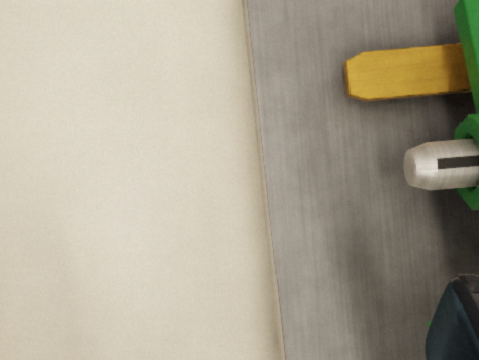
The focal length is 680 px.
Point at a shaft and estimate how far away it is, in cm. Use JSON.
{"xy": [419, 170], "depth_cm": 16.3}
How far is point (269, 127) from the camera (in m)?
0.20
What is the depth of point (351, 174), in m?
0.20
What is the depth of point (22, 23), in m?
0.21
